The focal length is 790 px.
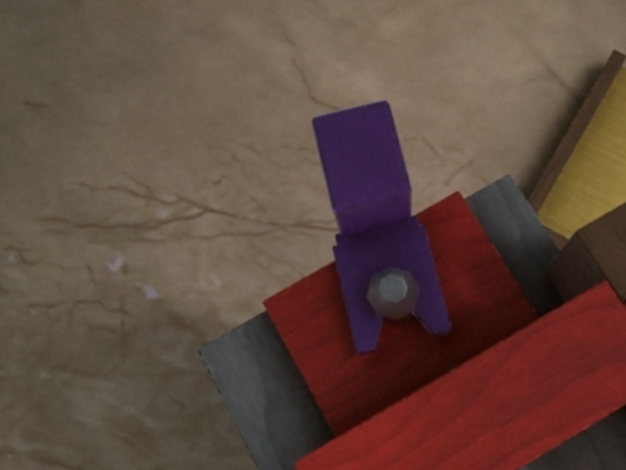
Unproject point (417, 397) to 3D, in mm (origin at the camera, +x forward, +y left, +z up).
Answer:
(124, -16, -26)

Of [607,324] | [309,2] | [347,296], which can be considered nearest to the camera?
[607,324]

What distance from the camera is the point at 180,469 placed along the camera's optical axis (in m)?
0.30

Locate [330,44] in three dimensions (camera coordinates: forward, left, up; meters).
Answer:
(0.337, -0.008, 0.081)

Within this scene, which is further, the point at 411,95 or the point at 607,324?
the point at 411,95

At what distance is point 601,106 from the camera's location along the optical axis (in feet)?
1.03

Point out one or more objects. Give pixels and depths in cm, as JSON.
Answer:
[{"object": "purple forked connector", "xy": [385, 241], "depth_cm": 14.9}]

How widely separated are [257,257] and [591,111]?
0.14 m

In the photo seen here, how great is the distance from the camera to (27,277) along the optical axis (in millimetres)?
327

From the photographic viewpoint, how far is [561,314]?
12.5cm

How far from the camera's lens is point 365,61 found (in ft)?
1.09

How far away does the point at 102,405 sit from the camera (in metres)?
0.31

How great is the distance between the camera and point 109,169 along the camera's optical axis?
0.34m

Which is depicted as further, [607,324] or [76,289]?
[76,289]

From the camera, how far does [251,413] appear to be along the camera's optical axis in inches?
6.24

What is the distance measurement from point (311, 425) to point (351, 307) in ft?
0.09

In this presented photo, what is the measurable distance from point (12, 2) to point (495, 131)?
0.22 m

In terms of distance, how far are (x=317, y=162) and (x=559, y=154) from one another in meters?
0.10
